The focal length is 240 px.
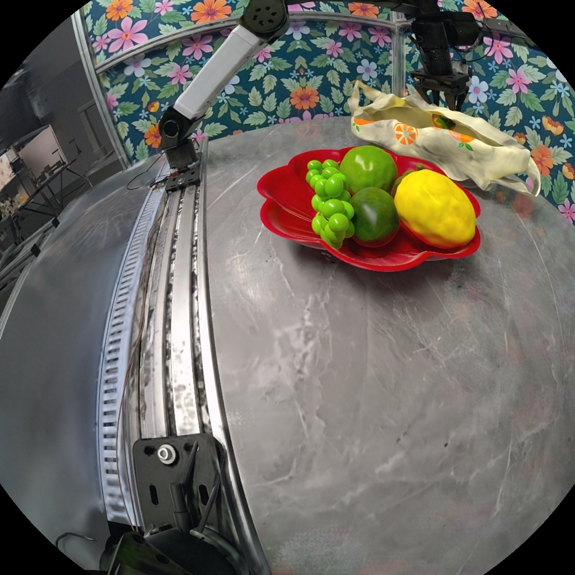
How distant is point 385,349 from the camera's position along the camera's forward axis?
0.561 ft

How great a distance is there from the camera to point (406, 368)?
0.159m

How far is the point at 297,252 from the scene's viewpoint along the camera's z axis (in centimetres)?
24.9

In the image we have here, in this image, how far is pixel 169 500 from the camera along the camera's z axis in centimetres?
10.3

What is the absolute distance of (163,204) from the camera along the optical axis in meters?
0.372

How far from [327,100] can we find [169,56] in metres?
0.556

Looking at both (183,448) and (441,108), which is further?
(441,108)

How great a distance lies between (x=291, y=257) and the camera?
246mm

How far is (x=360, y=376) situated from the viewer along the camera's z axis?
0.529 ft

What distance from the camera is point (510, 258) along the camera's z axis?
206 millimetres

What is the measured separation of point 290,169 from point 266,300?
0.577 feet

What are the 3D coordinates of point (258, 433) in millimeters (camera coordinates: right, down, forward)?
(-20, 100, 143)

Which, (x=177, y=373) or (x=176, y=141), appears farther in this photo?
(x=176, y=141)

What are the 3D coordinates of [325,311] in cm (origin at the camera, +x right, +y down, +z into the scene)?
(3.2, 2.0, 20.0)

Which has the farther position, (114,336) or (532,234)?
(532,234)

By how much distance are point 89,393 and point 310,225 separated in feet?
0.969

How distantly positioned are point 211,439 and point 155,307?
0.149 meters
